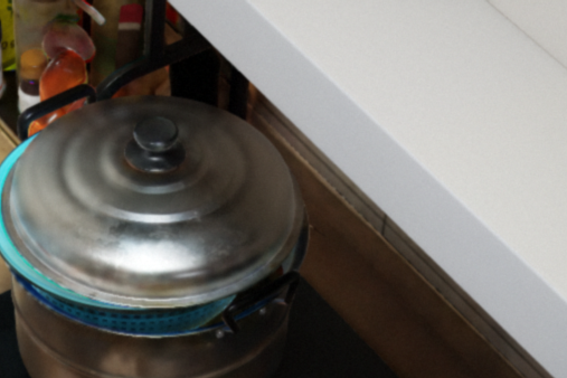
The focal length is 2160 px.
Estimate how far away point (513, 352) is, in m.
2.177
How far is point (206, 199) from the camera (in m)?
1.954
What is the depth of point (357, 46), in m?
1.440
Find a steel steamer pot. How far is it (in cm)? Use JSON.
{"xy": [225, 353], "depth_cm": 200.1}
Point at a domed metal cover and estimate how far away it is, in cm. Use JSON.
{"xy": [191, 200], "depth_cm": 195.0}
